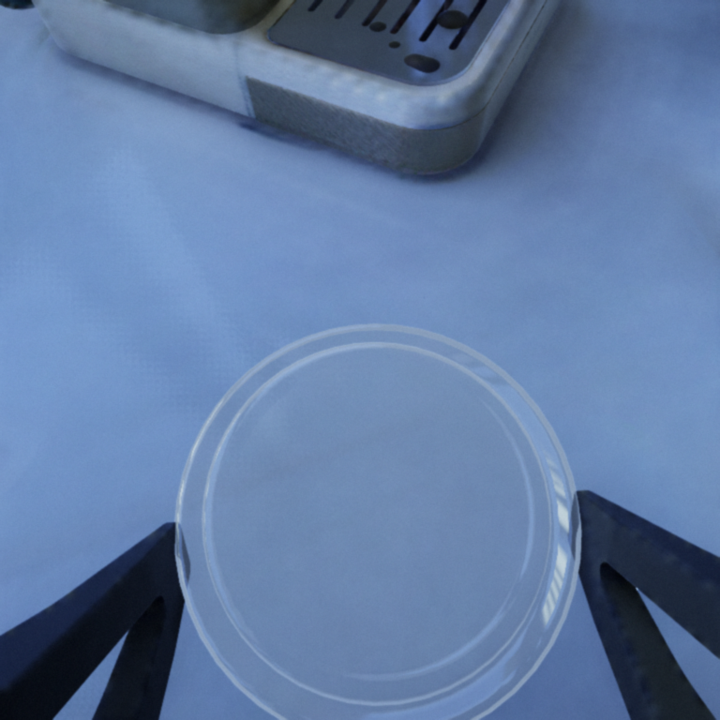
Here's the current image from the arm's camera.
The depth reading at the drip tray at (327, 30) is 228 mm.
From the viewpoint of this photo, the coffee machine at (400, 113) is 214 mm away.
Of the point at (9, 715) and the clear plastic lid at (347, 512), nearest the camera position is the point at (9, 715).
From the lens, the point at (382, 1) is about 282 mm away.
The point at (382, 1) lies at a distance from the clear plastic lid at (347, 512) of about 289 mm.
